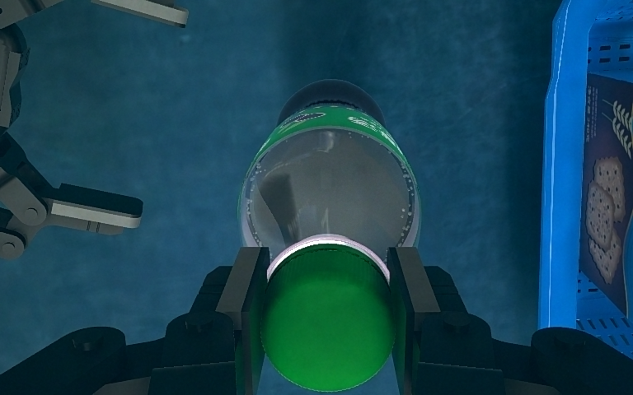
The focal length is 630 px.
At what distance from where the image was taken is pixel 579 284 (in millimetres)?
438

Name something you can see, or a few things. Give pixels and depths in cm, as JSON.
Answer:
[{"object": "drink bottle", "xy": [325, 135], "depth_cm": 19.7}]

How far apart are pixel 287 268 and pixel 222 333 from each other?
0.034 m

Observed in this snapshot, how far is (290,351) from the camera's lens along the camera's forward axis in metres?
0.137

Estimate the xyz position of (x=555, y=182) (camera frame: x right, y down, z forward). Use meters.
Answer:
(0.120, -0.008, 0.314)

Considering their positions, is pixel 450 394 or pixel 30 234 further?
pixel 30 234

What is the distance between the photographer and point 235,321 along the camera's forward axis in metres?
0.122

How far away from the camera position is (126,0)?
25.0 centimetres

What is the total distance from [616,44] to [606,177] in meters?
0.085

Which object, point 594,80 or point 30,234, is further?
point 594,80

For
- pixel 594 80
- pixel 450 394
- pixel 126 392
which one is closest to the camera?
pixel 450 394

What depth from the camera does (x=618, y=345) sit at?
410 mm

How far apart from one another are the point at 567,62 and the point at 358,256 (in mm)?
203

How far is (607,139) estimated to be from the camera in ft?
1.226

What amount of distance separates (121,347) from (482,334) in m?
0.062

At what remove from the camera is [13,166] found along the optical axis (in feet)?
0.878

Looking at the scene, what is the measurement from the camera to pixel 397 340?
0.135 meters

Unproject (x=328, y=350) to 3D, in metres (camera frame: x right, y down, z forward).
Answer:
(0.003, 0.033, 0.136)
